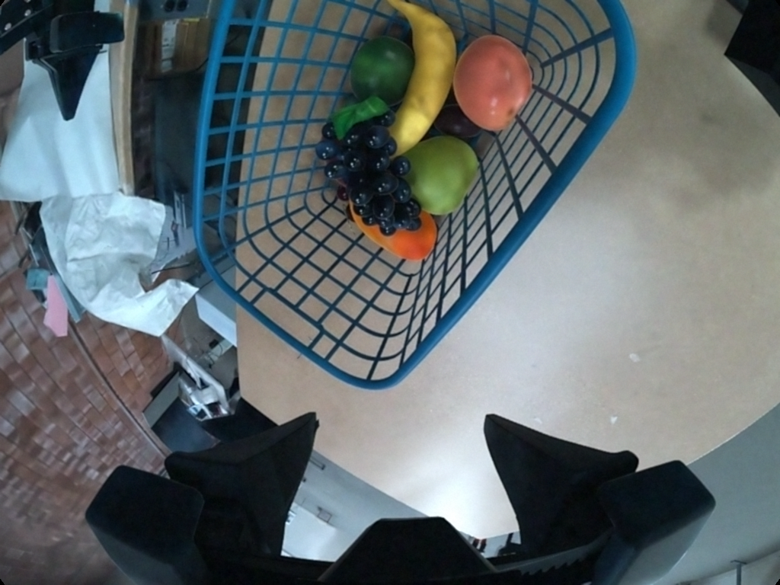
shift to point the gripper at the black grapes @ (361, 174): Left 2.7 centimetres; up 12.1 centimetres
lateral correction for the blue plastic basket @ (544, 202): Right
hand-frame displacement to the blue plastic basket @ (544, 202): Right 6.9 centimetres; up 10.2 centimetres; forward 2.0 centimetres
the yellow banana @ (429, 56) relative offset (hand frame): Right 2.9 centimetres; up 22.8 centimetres; forward 14.7 centimetres
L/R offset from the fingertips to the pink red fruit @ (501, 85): Right 7.3 centimetres
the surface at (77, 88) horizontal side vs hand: Left
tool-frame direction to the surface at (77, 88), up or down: Up
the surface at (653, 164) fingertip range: 31.1 centimetres
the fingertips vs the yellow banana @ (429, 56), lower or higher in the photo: Lower
